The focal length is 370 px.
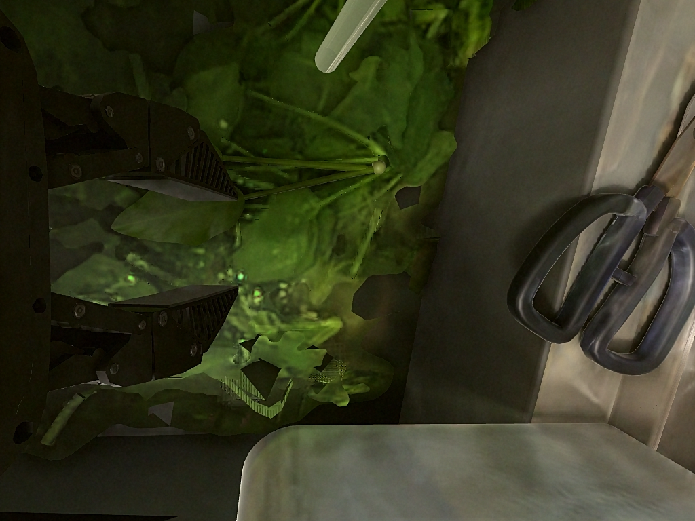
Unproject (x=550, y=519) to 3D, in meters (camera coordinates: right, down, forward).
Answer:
(0.062, 0.079, 0.114)

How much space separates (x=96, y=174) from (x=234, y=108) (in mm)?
157

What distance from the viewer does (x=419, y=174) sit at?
27.9 cm

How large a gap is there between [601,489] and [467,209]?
169 millimetres

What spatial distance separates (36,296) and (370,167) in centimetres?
21.7

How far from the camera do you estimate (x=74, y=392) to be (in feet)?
0.827

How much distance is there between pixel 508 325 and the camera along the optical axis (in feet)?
0.670

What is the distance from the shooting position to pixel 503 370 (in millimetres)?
204

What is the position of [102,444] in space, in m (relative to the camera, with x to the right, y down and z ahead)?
(-0.178, 0.134, 0.268)

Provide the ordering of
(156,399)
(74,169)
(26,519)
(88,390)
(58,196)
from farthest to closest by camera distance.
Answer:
(156,399), (88,390), (58,196), (74,169), (26,519)

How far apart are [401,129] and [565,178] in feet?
0.372

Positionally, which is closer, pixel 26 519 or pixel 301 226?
pixel 26 519

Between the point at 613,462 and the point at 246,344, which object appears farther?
the point at 246,344

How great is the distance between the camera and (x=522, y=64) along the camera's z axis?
0.213m

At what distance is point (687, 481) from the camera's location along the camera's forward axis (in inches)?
5.65

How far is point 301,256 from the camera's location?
27.1 centimetres

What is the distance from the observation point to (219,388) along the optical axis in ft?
0.896
